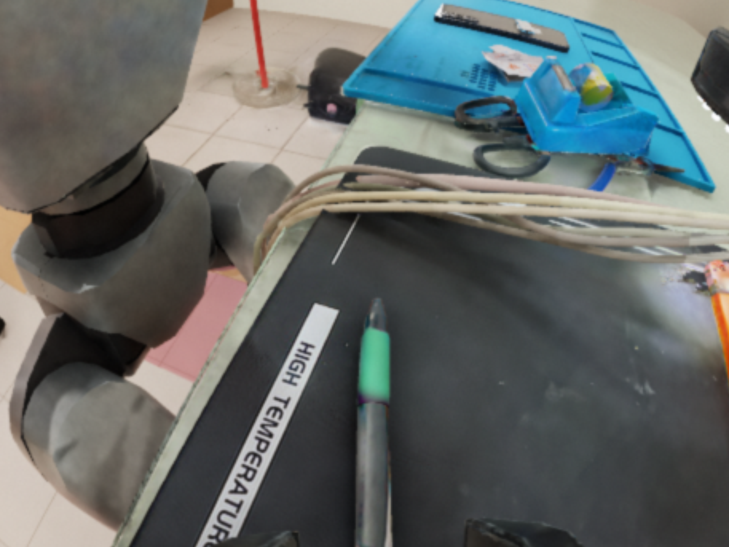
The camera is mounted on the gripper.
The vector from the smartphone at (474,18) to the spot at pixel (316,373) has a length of 0.468 m.
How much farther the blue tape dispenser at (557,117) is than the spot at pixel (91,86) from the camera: 0.084 m.
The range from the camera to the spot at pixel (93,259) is 0.230 m.
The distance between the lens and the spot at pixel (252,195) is 0.354 m.
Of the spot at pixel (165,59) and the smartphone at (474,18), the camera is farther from the smartphone at (474,18).
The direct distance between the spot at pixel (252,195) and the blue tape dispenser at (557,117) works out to 0.240 m.
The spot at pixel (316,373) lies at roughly 0.135 m from the camera.
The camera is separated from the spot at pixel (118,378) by 0.247 m.
